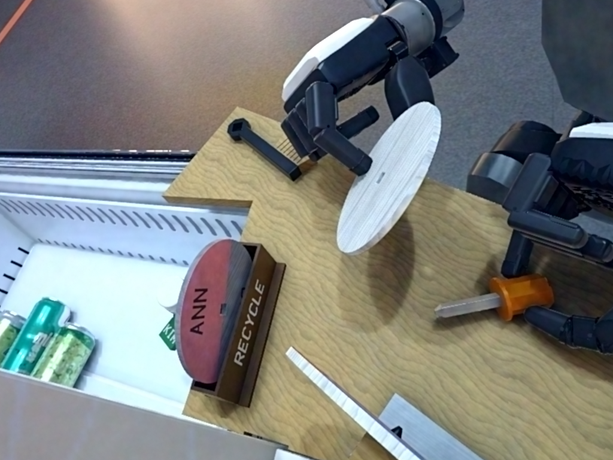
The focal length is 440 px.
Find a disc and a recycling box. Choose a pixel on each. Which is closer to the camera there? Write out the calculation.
Disc: pixel (404, 164), depth ≈ 28.9 cm
Recycling box: pixel (263, 279), depth ≈ 41.2 cm
Depths: 28.9 < 41.2
Closer: disc
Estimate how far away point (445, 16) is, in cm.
43.3
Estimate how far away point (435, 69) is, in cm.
45.2
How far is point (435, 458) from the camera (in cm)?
29.8
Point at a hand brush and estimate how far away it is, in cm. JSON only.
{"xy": [289, 159], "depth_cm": 48.4}
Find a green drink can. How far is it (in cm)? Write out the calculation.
Pixel: (64, 361)
Opposite edges: (47, 346), (83, 365)
Size in pixels = √((83 - 47)² + (365 - 346)²) = 41 px
Actual size ≈ 6.5 cm
Distance = focal length × actual size / size in pixels = 440 × 6.5 / 41 = 69.8 cm
